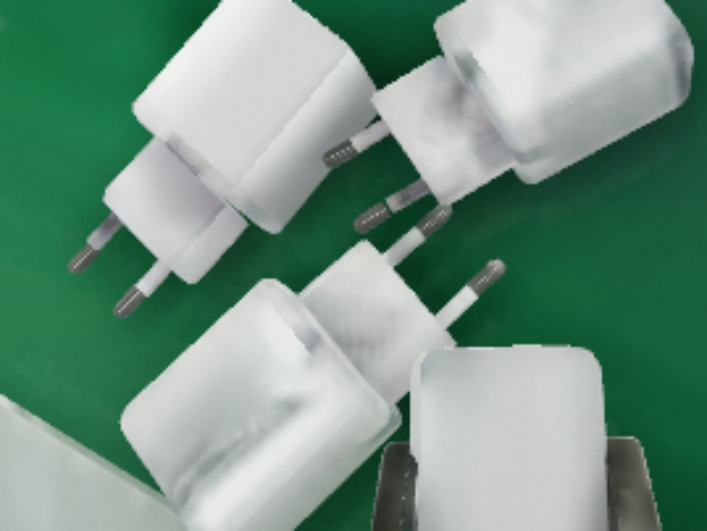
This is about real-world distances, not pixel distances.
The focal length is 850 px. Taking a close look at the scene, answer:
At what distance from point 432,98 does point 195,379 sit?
7.9cm

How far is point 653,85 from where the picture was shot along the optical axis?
0.174 meters

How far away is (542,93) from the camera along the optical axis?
0.569 ft

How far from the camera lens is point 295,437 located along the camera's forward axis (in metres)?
0.170

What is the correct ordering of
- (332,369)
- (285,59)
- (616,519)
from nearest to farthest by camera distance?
(616,519) < (332,369) < (285,59)

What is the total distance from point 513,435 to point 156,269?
110mm

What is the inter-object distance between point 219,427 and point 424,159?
7.1cm

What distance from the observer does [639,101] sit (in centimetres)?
17.8

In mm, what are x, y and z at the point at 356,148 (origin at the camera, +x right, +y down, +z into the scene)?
(1, -27, 200)

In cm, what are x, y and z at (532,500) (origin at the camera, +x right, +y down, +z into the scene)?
(2.6, 3.4, 12.0)

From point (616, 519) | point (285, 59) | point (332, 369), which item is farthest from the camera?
point (285, 59)

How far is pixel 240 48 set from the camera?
0.654ft

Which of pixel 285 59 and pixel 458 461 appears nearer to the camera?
pixel 458 461

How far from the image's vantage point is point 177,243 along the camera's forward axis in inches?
7.96

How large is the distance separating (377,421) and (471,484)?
0.054 meters

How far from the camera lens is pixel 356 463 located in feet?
0.610

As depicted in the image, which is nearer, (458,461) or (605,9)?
(458,461)

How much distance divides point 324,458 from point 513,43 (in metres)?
0.095

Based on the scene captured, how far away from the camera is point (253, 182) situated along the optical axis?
7.61 inches

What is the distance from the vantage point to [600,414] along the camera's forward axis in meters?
0.127

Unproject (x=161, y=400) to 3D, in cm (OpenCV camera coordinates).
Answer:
(-3.8, 2.7, 18.0)

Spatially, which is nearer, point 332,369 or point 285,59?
point 332,369
